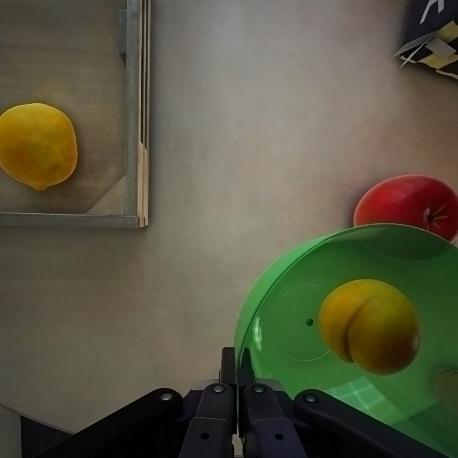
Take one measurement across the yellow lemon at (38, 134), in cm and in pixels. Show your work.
Real size: about 6.3 cm
Endpoints: (38, 103), (38, 190)
Size in pixels = 190 - 103 = 87 px
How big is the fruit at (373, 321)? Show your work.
Real size: about 5.4 cm
Endpoints: (355, 363), (389, 284)
Size in pixels = sqrt((389 - 355)^2 + (363 - 284)^2) = 86 px
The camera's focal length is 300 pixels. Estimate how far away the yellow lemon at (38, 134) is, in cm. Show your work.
Depth = focal length * real size / size in pixels = 300 * 6.3 / 87 = 21.7 cm
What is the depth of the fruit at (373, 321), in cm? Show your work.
Depth = focal length * real size / size in pixels = 300 * 5.4 / 86 = 18.8 cm
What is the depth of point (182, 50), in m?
0.268
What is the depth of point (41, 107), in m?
0.211
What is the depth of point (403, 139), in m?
0.299
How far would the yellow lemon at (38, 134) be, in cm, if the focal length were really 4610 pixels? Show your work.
Depth = focal length * real size / size in pixels = 4610 * 6.3 / 87 = 333.8 cm
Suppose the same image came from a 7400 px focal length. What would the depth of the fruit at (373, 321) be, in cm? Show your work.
Depth = focal length * real size / size in pixels = 7400 * 5.4 / 86 = 464.7 cm
